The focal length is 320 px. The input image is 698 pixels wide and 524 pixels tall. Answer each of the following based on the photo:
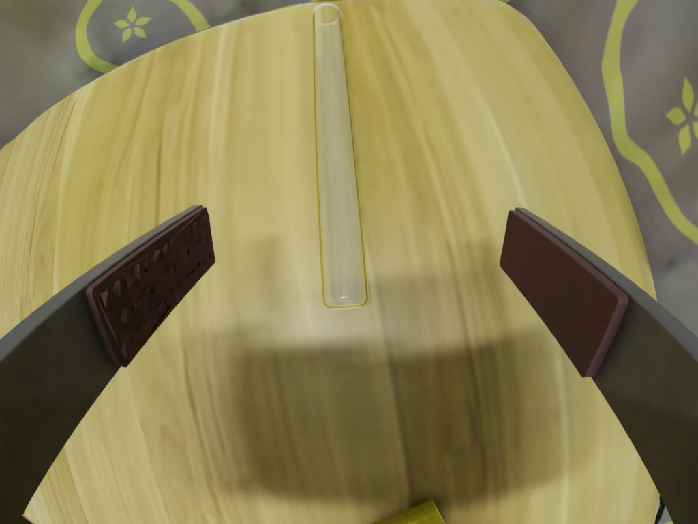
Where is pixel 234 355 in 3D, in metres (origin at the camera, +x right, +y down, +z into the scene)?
(-0.054, 0.044, 0.141)

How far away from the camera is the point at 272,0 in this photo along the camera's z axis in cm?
18.7

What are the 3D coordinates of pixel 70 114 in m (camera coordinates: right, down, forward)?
(-0.252, -0.133, 0.191)

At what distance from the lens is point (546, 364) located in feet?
0.432

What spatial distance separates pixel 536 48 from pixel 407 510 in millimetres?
307

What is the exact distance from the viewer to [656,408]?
0.101 ft

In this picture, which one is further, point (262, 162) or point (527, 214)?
point (262, 162)

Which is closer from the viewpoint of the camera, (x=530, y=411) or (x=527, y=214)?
(x=527, y=214)

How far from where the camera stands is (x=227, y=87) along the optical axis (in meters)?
0.177

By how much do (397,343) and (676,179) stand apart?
0.180m

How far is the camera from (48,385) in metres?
0.034

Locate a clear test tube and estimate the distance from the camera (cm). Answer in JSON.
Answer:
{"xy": [341, 282], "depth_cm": 12.6}

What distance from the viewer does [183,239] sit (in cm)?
8.1

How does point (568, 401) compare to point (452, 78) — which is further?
point (452, 78)

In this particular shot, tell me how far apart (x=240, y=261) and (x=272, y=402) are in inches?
2.72

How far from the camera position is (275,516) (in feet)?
0.400

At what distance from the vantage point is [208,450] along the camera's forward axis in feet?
0.429

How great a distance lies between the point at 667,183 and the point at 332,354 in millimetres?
206
